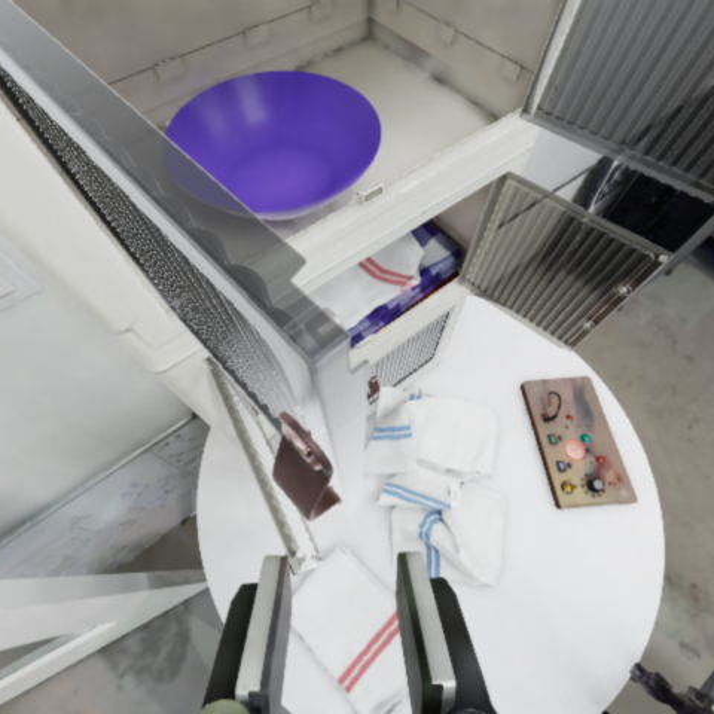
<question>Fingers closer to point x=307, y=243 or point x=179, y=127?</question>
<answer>point x=307, y=243</answer>
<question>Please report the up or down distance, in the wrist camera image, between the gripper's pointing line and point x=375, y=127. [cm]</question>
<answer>up by 18.6 cm</answer>
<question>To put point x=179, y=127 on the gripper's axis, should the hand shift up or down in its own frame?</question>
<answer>up</answer>
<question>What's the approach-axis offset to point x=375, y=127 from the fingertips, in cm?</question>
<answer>32.9 cm</answer>
